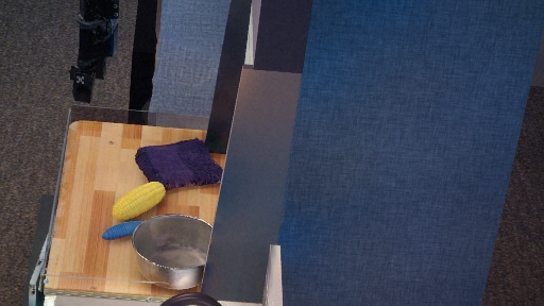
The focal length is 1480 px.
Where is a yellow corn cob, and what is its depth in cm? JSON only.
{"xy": [131, 202], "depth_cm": 200.0}
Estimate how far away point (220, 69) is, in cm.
209.0
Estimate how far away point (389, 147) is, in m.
2.290
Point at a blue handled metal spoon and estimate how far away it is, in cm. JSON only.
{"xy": [123, 227], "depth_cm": 197.4}
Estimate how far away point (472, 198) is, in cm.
234.7
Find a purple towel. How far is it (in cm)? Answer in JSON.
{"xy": [191, 169], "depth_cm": 209.5}
